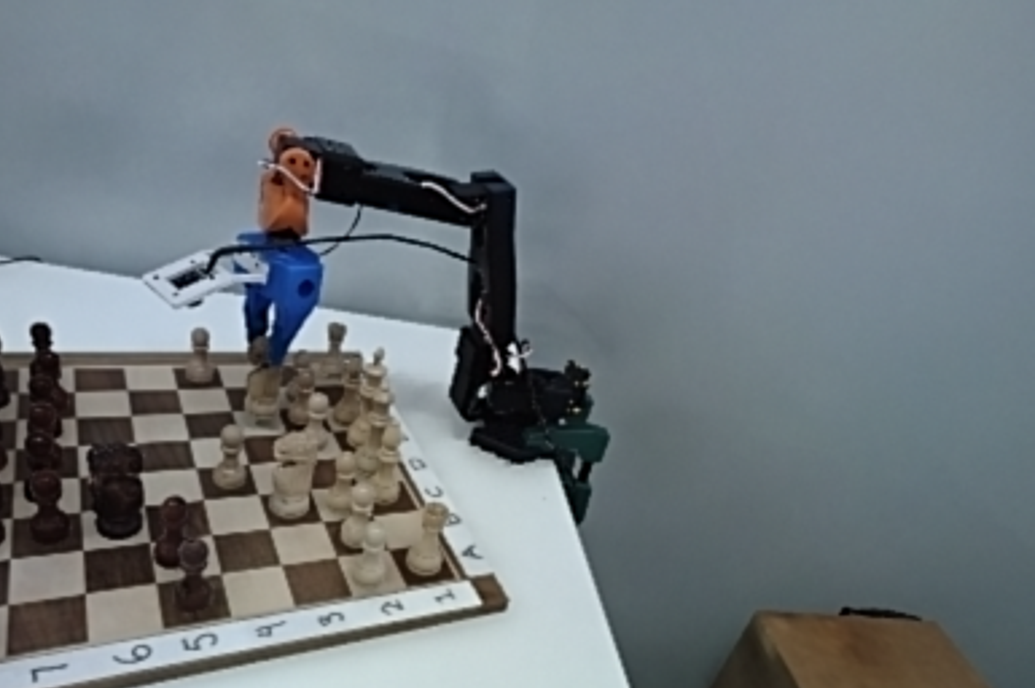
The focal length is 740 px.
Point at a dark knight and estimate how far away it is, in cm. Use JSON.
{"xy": [122, 509], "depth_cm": 49.0}
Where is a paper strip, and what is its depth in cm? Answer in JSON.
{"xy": [4, 675], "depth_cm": 39.9}
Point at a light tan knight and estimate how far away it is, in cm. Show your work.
Pixel: (264, 391)
Edges: (260, 418), (266, 336)
Apparent size = √((266 − 260)² + (418 − 336)²) = 82 px
Real size ≈ 7.3 cm
Depth = focal length × real size ÷ apparent size = 740 × 7.3 ÷ 82 = 65.9 cm
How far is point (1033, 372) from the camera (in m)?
1.150
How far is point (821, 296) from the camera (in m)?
1.014
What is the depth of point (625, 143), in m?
0.857
